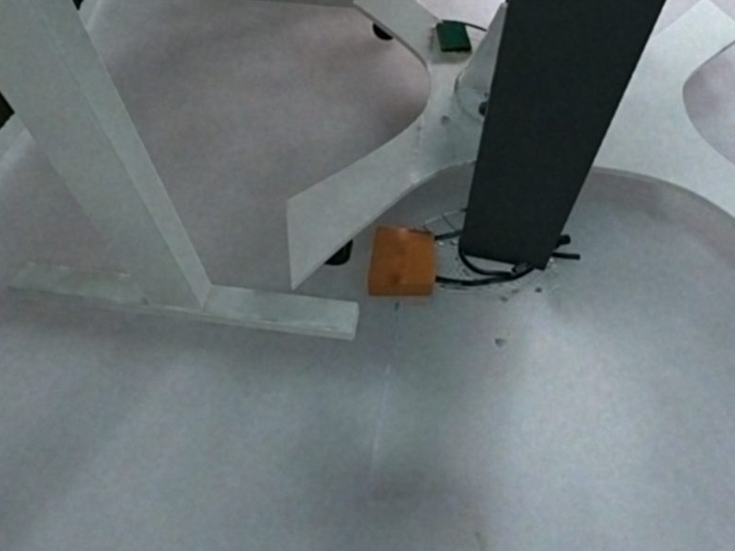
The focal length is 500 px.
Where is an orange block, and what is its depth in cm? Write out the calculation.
Position in the image: (403, 251)
Edge pixels: (401, 228), (401, 296)
Size in pixels = 296 - 228 = 68 px
Real size ~ 11.1 cm
Distance from the camera = focal length * real size / size in pixels = 500 * 11.1 / 68 = 81.6 cm
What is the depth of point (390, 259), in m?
0.77
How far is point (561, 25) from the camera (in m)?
0.50
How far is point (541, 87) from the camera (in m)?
0.56
